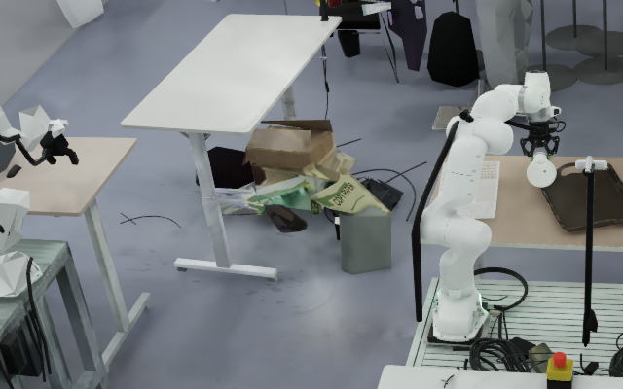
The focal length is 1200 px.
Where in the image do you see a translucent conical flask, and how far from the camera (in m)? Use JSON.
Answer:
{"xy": [534, 171], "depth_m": 4.236}

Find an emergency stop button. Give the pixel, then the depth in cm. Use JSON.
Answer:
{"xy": [562, 377], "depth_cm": 355.4}

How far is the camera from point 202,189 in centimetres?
555.8

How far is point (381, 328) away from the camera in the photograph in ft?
17.396

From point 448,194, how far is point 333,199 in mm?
1859

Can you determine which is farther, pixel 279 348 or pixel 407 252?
pixel 407 252

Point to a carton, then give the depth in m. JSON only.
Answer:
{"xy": [320, 134], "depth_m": 6.133}

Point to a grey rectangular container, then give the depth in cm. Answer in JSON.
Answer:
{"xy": [374, 225], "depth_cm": 563.4}

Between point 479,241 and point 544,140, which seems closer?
point 479,241

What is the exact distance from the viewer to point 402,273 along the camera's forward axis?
563.0 centimetres

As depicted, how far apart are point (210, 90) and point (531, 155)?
180.0cm

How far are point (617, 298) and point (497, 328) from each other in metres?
0.424

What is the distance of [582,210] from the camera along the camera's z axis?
424.7 centimetres

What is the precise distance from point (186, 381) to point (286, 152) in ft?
4.669

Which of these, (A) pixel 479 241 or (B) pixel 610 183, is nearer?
(A) pixel 479 241

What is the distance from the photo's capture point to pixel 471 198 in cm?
382.1

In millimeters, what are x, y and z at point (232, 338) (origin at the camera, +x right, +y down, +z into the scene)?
(-358, 652, 5387)

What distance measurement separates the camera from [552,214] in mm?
4265

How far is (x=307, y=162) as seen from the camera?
6051 millimetres

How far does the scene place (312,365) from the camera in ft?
16.898

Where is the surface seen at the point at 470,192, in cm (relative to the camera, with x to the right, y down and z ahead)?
(50.7, -0.8, 380.9)
